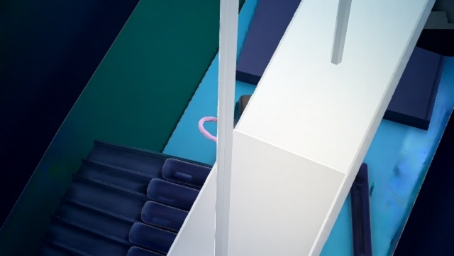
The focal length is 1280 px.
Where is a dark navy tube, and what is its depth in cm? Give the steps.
Pixel: (160, 235)
Edges: (148, 248), (155, 227)
Apparent size = √((155 − 148)² + (248 − 227)²) = 22 px
Actual size ≈ 3.0 cm
Distance from the camera = focal length × actual size ÷ apparent size = 1280 × 3.0 ÷ 22 = 174.5 cm
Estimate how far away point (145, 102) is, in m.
2.285
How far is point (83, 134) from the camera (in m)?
2.248
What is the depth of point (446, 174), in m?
3.078
